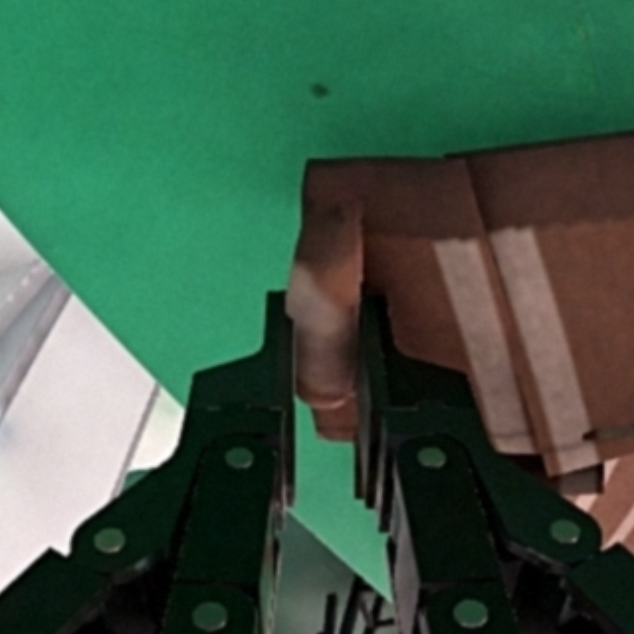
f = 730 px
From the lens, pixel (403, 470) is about 9.8 cm away.
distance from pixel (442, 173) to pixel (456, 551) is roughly 6.5 cm
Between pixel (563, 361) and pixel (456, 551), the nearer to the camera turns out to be pixel (456, 551).
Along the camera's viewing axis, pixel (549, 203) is 12.5 cm out.
